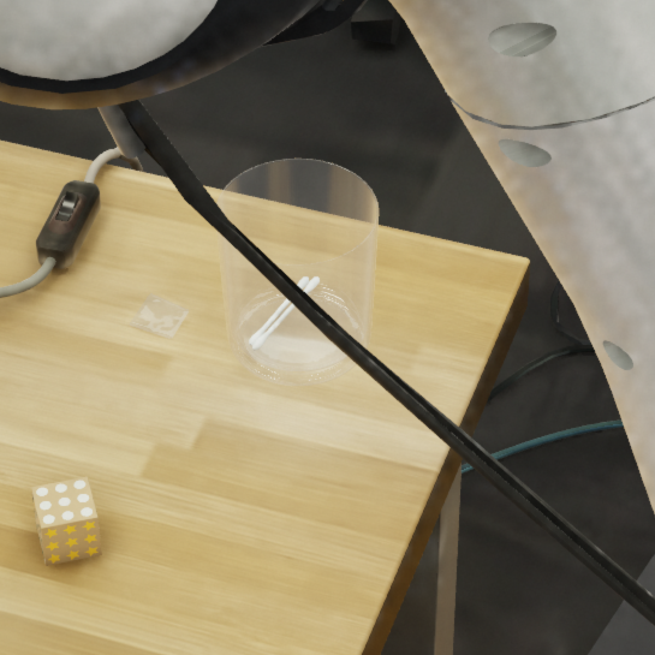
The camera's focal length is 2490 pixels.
### Camera-to-black inline switch at [82, 209] range? Round it.
about 1.5 m

### Along the viewing direction, how far away is the lamp cord at [35, 278]? Round it.
about 1.4 m

### Is the point at [375, 185] out past 6 m from the camera?
no

### What distance is there between the black inline switch at [82, 209] and the point at [192, 653]? Round it.
about 0.3 m

### Judge whether the point at [536, 45] lies more than 0.3 m away from the camera.
yes

